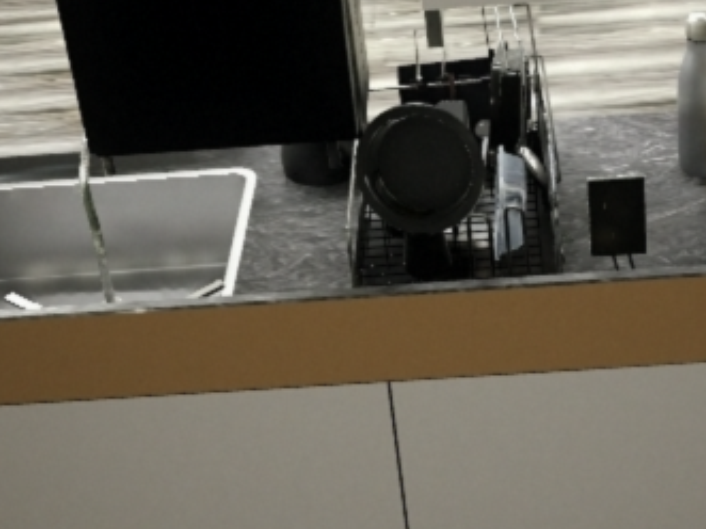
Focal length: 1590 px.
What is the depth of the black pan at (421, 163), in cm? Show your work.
Real size ~ 18.2 cm
Edge pixels: (419, 102), (419, 234)
Apparent size = 234 - 102 = 132 px
Depth = focal length * real size / apparent size = 1590 * 18.2 / 132 = 219.2 cm
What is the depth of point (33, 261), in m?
2.647
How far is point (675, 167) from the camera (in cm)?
247.0
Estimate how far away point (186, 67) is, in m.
1.910
